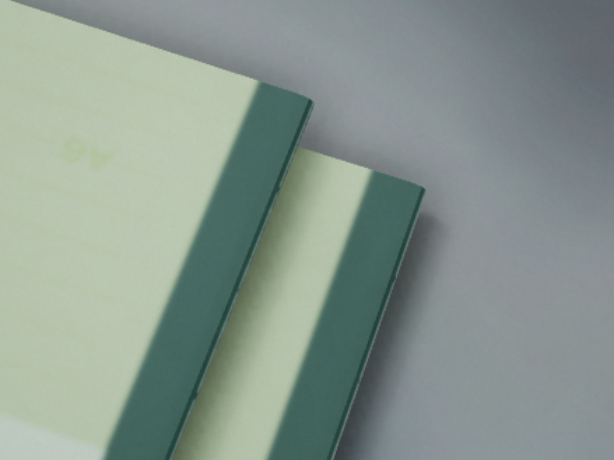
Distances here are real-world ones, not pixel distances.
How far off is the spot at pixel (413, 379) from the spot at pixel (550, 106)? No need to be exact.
Roughly 6 centimetres
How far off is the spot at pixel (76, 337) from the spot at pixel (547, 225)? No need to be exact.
Roughly 8 centimetres
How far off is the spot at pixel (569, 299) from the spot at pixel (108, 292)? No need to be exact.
Roughly 8 centimetres
